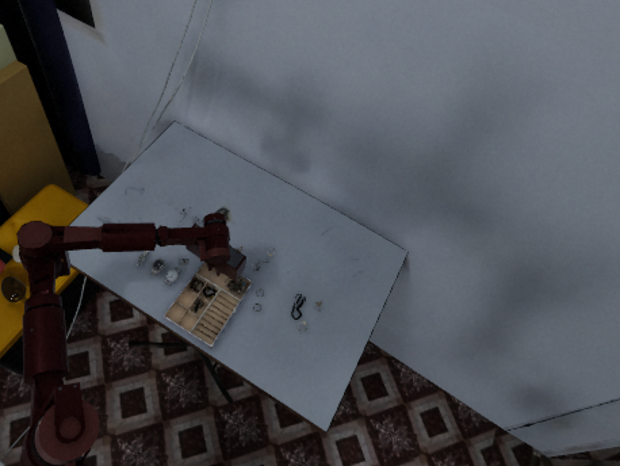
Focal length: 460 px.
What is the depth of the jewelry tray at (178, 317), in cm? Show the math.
Real size ≈ 16.1 cm
Edge pixels: (185, 286), (232, 316)
Size in pixels = sqrt((232 - 185)^2 + (316 - 286)^2) = 56 px
Depth = focal length * real size / size in pixels = 460 * 16.1 / 56 = 132.3 cm
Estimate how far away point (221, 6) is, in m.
1.181
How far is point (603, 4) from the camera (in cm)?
75.4
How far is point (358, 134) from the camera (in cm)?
124.4
